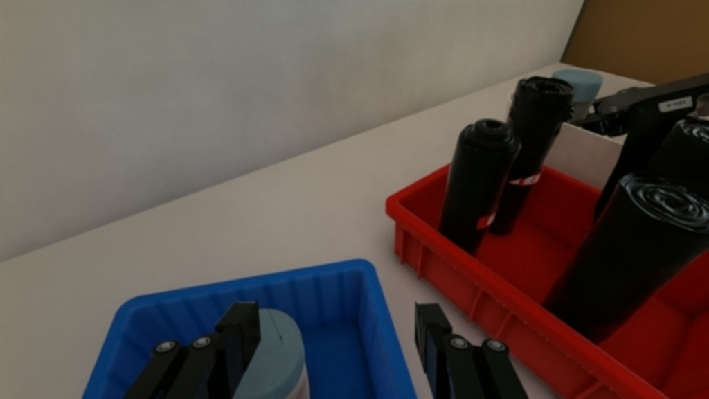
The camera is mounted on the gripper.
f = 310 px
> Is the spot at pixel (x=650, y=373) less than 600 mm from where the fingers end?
Yep.
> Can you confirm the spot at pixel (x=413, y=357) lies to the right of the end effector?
Yep.
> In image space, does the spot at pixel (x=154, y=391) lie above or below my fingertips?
The spot at pixel (x=154, y=391) appears below the fingertips in the image.
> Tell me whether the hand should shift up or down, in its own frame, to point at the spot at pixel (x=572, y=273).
The gripper should go down.
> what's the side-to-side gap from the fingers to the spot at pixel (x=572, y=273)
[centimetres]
About 14.3 cm to the right, I think.
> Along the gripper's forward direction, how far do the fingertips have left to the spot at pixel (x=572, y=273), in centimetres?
The spot at pixel (x=572, y=273) is 7.3 cm ahead.
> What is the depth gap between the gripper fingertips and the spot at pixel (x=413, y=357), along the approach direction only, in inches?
About 4.5 in.
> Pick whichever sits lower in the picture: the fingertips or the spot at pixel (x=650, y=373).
The spot at pixel (x=650, y=373) is lower in the picture.
